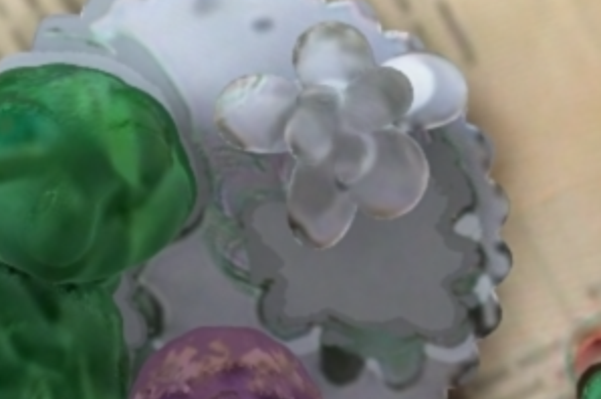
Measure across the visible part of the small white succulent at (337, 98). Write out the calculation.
Physical size ~ 2.2 cm
Opposite edges: (296, 41), (414, 205)
Size in pixels = sqrt((414 - 296)**2 + (205 - 41)**2) = 202 px
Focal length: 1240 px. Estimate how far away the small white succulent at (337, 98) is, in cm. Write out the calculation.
Depth = focal length * physical size / size in pixels = 1240 * 2.2 / 202 = 13.5 cm
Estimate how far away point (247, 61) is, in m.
0.144
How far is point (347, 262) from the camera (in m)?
0.151
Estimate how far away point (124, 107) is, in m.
0.140
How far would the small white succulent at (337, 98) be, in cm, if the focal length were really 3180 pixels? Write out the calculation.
Depth = focal length * physical size / size in pixels = 3180 * 2.2 / 202 = 34.6 cm
